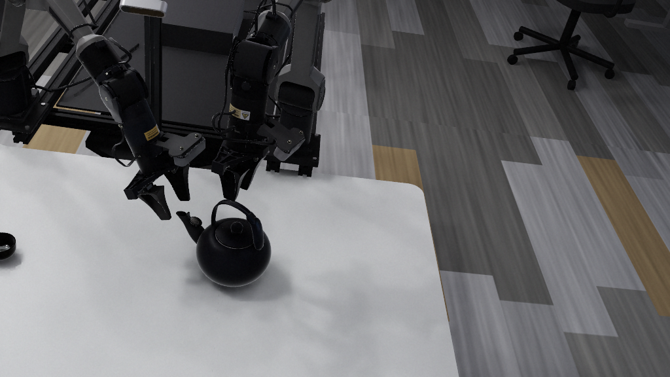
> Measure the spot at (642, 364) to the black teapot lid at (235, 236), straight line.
about 1.67 m
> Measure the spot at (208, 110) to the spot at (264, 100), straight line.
about 0.63 m
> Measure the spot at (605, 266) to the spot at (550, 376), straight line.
about 0.66 m
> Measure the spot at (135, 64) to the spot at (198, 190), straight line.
about 0.53 m
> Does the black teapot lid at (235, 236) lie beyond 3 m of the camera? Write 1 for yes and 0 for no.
0
